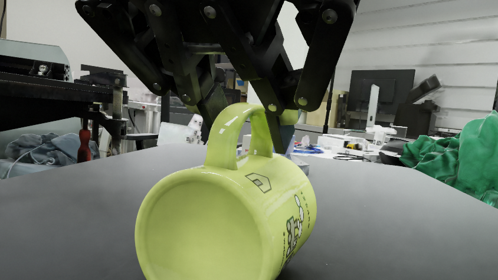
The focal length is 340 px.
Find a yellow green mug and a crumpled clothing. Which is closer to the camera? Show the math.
Yellow green mug: pixel (193, 220), depth ≈ 18.1 cm
Crumpled clothing: pixel (56, 147), depth ≈ 165.8 cm
Comparison: 18.1 < 165.8
Closer: yellow green mug
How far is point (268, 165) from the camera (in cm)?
22.2
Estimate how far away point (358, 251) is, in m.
0.31
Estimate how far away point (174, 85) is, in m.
0.20
